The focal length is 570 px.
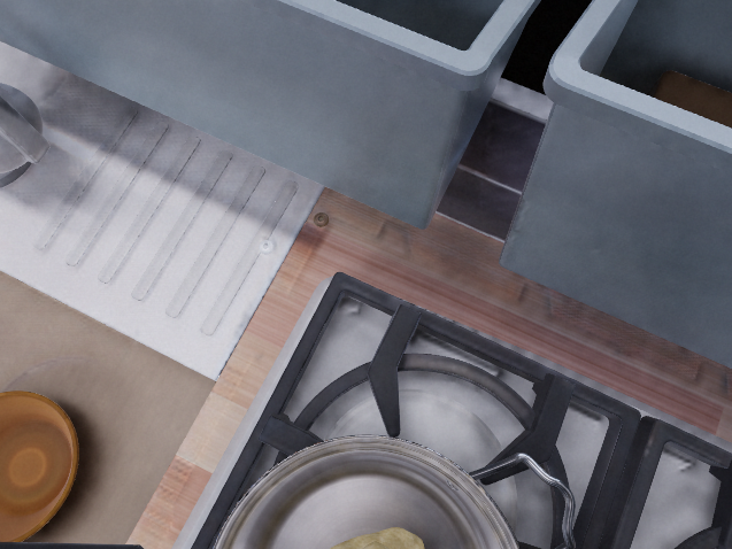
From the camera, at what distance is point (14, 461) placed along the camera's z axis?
0.327 metres

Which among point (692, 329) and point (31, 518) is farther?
point (31, 518)

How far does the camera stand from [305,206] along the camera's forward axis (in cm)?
27.4

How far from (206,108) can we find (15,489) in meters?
0.258

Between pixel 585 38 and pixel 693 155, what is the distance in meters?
0.028

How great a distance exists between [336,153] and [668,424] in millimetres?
164

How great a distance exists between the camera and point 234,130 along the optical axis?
0.210 metres

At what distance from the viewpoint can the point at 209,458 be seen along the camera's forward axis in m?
0.241

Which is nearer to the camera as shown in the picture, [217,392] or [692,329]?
[692,329]

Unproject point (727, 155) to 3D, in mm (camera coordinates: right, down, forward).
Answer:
(61, -20, 96)

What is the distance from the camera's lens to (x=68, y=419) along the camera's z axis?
1.019ft

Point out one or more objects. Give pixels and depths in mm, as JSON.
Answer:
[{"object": "tap lever", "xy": [7, 133], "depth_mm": 222}]

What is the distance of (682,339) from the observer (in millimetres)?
197

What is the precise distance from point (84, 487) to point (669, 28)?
34.9 cm

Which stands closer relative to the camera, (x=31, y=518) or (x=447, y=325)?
(x=447, y=325)

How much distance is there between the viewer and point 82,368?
1.138 ft

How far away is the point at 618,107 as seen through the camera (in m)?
0.098

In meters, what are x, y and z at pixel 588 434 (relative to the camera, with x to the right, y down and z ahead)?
(0.090, 0.065, 0.231)
